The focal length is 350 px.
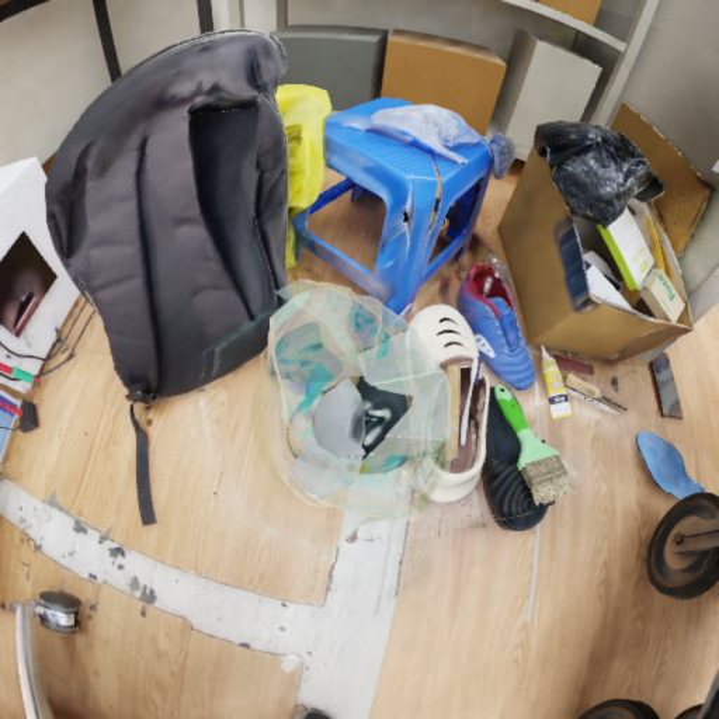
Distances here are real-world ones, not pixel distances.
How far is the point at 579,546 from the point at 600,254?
0.500m

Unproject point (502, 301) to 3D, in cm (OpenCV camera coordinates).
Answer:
(24.1, -9.9, 55.3)

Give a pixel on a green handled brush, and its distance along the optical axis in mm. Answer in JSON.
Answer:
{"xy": [538, 459], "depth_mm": 401}

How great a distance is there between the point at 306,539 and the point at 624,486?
54.4cm

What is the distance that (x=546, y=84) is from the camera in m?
0.605

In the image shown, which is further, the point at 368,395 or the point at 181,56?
the point at 368,395

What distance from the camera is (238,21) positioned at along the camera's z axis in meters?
0.529

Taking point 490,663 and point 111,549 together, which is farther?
point 111,549

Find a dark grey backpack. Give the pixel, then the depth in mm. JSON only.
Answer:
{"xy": [167, 187], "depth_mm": 300}

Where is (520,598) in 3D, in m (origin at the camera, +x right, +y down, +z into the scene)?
(0.232, 0.346, 0.386)

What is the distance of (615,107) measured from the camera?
0.555 meters

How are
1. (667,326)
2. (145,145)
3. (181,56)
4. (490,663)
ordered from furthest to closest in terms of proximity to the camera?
(667,326) → (490,663) → (145,145) → (181,56)

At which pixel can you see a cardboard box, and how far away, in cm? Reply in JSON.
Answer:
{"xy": [604, 333], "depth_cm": 47.9}

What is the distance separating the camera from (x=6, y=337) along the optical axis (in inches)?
15.00

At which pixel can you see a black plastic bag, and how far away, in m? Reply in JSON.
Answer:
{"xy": [589, 152], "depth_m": 0.348}

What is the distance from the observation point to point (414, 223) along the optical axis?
1.364ft

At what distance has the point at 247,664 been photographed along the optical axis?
0.322 m

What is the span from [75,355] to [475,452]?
716mm

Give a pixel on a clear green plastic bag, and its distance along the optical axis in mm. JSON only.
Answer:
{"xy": [312, 364], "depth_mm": 442}

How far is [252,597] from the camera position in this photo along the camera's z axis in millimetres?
372

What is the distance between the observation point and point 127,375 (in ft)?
1.290

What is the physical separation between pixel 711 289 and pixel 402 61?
0.838m

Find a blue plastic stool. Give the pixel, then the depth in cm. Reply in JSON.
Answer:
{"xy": [379, 174], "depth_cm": 39.2}
